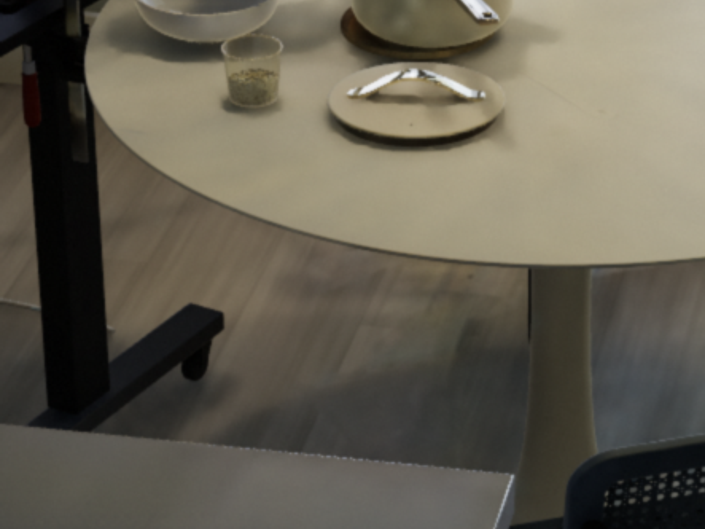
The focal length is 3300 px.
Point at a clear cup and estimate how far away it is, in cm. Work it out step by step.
Position in the image: (261, 67)
Opposite edges: (225, 70), (279, 70)
Size in pixels = 279 − 225 = 54 px
Real size ≈ 6.1 cm
Distance from the camera = focal length × real size ÷ size in pixels = 3300 × 6.1 ÷ 54 = 372.8 cm
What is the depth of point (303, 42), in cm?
392.8
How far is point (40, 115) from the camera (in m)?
4.128
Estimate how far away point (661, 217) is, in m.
3.533
